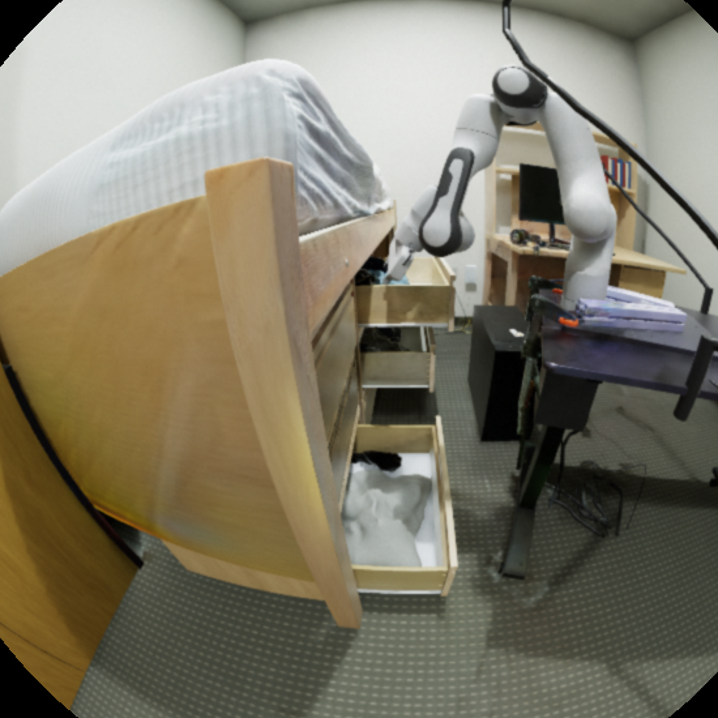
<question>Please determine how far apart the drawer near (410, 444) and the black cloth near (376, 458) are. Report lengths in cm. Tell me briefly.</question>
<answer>Best guess: 15.1 cm.</answer>
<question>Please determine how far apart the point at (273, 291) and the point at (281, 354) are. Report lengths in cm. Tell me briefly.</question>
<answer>Roughly 5.9 cm in a straight line.</answer>
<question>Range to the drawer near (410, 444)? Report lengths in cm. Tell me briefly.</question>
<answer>Roughly 121.5 cm.</answer>
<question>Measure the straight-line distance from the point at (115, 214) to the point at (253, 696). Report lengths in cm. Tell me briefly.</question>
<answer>Close to 108.6 cm.</answer>
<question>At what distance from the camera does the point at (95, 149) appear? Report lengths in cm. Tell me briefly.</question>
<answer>Estimated at 33.3 cm.</answer>
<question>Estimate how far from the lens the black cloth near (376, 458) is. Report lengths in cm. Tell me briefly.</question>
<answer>I'd estimate 115.9 cm.</answer>
